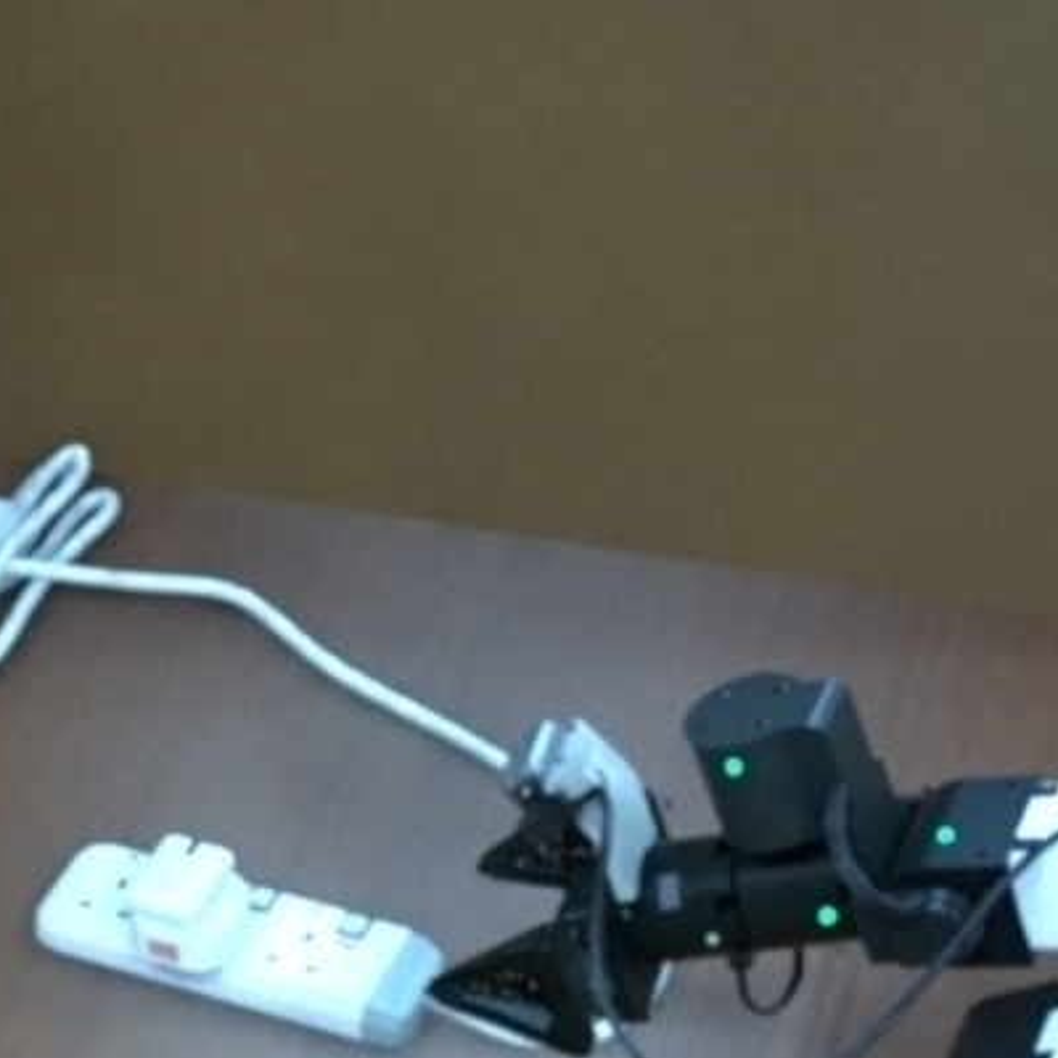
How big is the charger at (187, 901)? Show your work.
Real span ≈ 7.2 cm
Edges: (187, 839), (187, 970)
Span in the image = 970 - 839 = 131 px
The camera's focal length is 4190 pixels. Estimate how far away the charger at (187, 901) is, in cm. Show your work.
Distance = focal length * real span / span in the image = 4190 * 7.2 / 131 = 230.3 cm
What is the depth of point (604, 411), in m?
2.422
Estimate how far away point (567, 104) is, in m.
2.294
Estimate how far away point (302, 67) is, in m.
2.325
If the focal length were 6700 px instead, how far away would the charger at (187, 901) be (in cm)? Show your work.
Distance = focal length * real span / span in the image = 6700 * 7.2 / 131 = 368.2 cm
